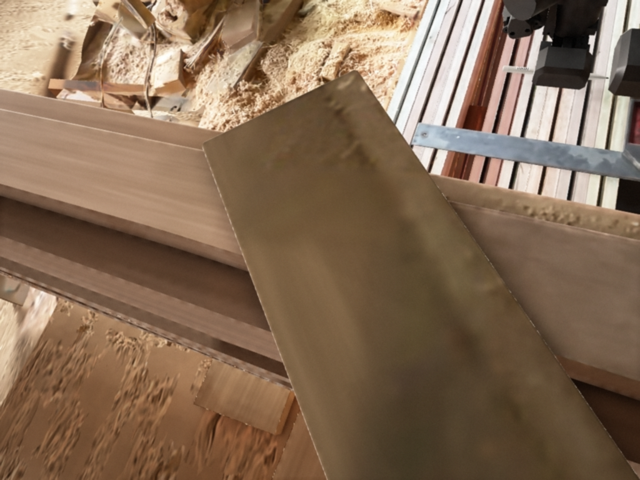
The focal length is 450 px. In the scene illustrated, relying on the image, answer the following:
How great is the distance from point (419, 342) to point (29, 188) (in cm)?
14.5

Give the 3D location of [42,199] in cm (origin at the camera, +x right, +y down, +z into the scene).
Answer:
(-9.9, -1.4, 16.1)

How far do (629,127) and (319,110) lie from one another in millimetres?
652

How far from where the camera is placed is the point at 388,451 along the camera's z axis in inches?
3.25

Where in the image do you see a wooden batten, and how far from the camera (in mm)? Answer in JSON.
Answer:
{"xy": [337, 219], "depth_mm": 106}

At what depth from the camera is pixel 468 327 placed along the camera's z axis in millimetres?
89

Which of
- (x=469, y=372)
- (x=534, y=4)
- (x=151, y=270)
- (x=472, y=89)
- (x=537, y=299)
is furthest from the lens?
(x=472, y=89)

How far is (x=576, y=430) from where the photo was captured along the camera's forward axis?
78 mm

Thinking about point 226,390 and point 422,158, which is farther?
point 226,390

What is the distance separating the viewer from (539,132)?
643mm

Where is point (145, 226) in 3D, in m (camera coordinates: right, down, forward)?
(-0.055, -0.004, 0.142)

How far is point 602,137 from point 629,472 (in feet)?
2.185

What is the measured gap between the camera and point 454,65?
72.8 cm

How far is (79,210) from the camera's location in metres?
0.155

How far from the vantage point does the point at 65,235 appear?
16.7 centimetres

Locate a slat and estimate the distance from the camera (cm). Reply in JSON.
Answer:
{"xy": [530, 92], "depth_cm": 69.1}

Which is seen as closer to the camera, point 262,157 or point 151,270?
point 262,157

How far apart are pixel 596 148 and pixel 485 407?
0.652m

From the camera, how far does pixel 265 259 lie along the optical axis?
0.105 meters
